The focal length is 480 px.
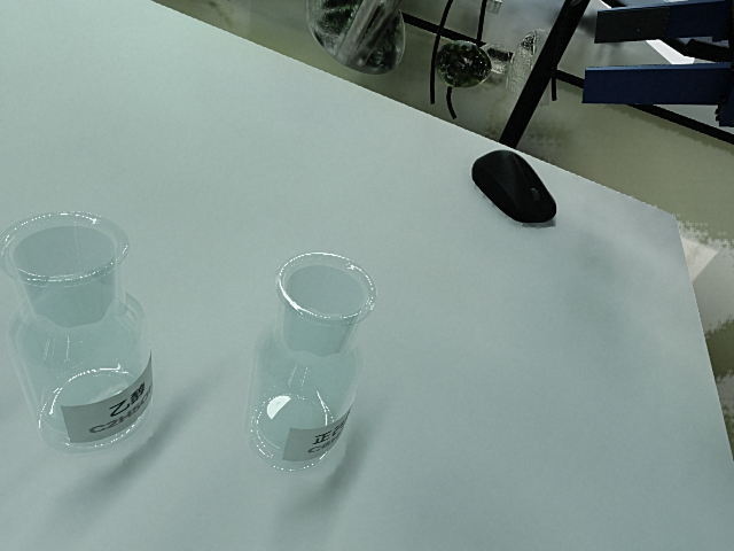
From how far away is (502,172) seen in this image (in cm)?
43.4

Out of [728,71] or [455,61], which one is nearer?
[728,71]

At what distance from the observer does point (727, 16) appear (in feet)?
1.217

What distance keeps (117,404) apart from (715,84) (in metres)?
0.394

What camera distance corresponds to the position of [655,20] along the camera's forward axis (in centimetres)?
38.8

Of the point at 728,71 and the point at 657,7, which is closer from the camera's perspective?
the point at 728,71

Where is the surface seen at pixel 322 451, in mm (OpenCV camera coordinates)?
(-18, 73, 199)

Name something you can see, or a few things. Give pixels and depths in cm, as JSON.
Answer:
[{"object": "clear reagent bottle", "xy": [299, 362], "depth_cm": 16.8}, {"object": "black wireless computer mouse", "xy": [510, 177], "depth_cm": 42.9}]

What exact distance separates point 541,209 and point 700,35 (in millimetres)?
181

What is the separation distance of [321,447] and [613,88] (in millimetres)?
323

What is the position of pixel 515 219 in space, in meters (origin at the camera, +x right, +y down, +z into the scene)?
(0.131, -0.049, 0.423)

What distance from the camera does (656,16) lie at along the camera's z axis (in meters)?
0.386

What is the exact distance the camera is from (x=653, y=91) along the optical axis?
13.33 inches

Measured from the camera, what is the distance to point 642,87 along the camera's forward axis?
34.0 cm

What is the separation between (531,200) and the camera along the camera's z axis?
0.423 metres

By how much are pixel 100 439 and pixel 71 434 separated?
10 mm

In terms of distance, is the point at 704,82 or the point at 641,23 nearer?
the point at 704,82

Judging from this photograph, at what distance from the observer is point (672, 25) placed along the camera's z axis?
0.389 m
